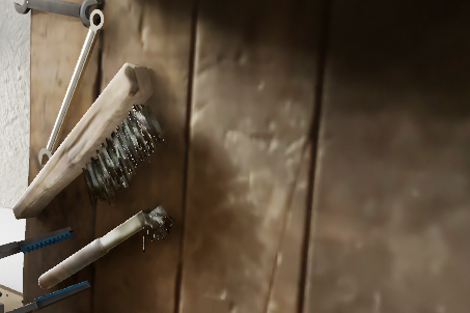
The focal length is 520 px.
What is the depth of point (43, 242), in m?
0.48
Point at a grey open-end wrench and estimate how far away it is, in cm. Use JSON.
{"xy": [33, 4], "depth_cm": 51.5}
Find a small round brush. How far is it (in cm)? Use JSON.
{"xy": [134, 224], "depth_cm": 43.8}
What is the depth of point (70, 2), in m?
0.48
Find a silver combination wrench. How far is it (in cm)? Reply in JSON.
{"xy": [57, 125], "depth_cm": 50.4}
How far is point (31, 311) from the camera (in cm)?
46.6
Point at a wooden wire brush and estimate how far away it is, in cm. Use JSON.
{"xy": [129, 91], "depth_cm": 41.5}
